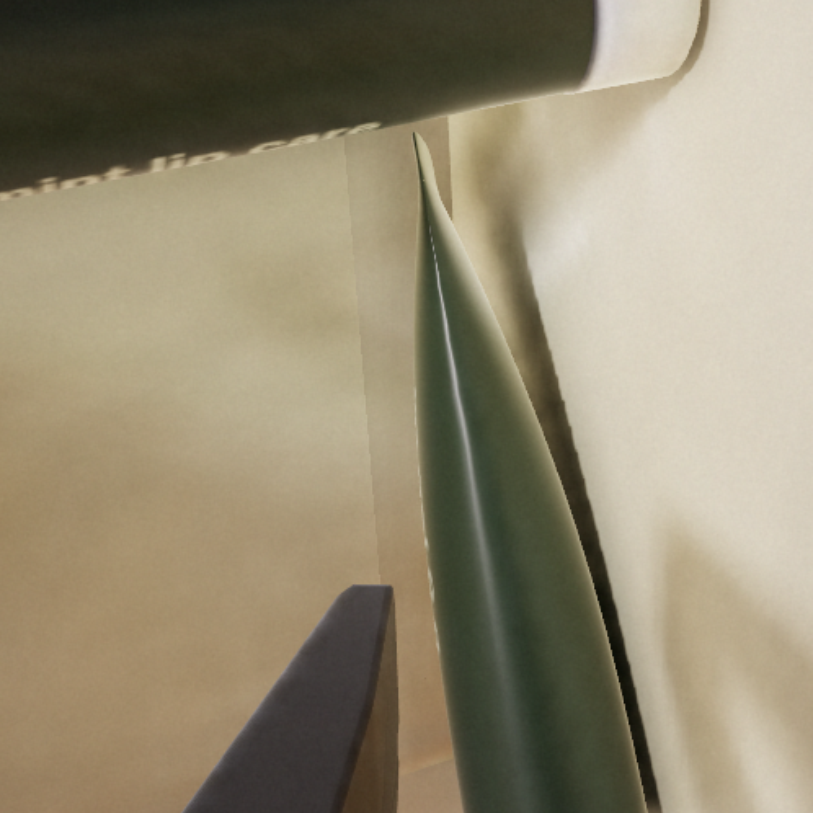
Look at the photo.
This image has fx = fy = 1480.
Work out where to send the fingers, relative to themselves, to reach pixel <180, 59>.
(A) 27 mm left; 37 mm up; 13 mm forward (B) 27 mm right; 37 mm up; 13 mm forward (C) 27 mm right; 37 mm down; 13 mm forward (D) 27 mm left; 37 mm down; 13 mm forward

A

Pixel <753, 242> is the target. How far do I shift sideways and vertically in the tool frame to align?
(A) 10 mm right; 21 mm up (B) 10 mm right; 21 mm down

A

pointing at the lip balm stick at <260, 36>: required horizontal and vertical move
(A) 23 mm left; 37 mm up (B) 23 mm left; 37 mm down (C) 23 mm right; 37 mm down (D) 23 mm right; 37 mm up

A

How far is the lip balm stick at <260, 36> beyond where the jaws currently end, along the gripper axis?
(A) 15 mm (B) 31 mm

A

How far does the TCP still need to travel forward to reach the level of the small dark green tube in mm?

31 mm

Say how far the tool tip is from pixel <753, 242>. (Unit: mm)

30 mm

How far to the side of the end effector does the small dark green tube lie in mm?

5 mm left

